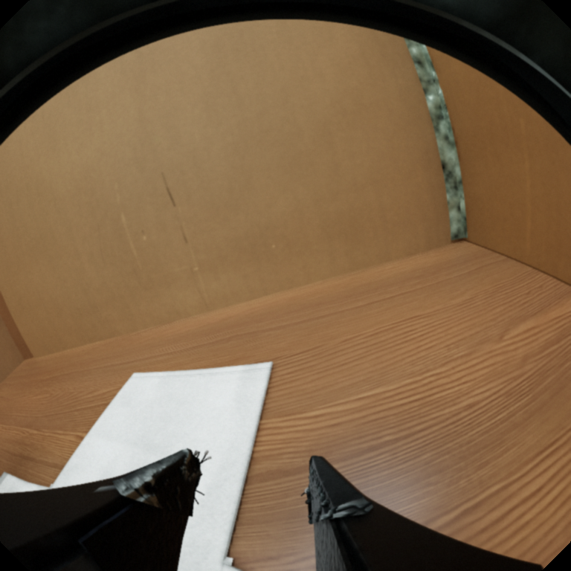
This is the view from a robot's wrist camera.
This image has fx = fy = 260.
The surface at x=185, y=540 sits 0.141 meters from the camera.
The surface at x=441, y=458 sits 0.168 meters from the camera.
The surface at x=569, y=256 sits 0.264 meters from the camera.
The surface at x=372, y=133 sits 0.501 meters from the camera.
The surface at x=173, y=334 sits 0.558 meters from the camera.
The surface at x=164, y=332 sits 0.579 meters from the camera.
